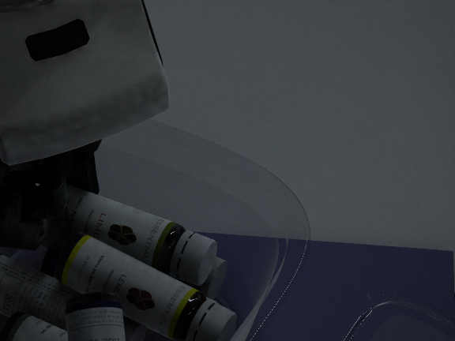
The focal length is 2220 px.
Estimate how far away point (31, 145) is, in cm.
76.3
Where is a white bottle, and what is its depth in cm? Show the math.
Position in the image: (171, 305)
Endpoints: (61, 252), (192, 318)
Size in pixels = √((192 - 61)² + (318 - 252)²) = 147 px
Actual size ≈ 6.4 cm
Distance = focal length · actual size / size in pixels = 2220 · 6.4 / 147 = 96.7 cm
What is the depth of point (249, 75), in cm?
109.5
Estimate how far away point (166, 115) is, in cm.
107.3
